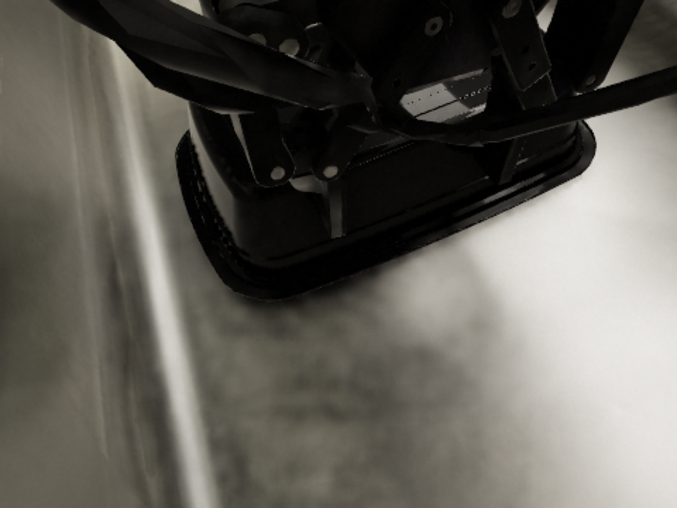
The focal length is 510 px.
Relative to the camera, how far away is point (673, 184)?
26.3 centimetres

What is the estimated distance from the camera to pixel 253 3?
13.2 cm

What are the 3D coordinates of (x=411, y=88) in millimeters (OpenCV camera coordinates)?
(23, -54, 165)

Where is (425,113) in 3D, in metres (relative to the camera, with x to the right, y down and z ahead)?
(0.040, -0.064, 0.235)

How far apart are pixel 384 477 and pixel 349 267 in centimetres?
9.7

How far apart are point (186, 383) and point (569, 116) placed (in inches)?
7.06

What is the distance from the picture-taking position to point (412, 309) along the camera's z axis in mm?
237

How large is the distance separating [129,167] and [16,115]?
0.091 metres

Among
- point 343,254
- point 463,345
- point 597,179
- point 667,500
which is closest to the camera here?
point 667,500

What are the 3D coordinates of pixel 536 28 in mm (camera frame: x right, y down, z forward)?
(61, -69, 157)

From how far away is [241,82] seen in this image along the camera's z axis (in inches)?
2.06

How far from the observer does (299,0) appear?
0.445 ft

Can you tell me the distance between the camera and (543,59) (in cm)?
16.8

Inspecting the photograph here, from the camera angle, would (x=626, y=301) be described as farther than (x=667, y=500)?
Yes

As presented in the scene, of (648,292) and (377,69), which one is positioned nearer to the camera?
(377,69)

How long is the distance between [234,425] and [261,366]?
0.091ft

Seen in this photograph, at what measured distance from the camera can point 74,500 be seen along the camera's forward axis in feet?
0.477

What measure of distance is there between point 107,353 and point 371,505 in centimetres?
12.0

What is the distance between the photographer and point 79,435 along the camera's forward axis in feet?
0.531

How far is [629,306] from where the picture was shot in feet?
0.740

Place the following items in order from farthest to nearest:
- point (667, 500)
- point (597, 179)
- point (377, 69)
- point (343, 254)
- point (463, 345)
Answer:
point (597, 179), point (343, 254), point (463, 345), point (667, 500), point (377, 69)

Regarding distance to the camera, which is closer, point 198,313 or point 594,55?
point 594,55

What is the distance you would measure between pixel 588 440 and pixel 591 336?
0.149 feet
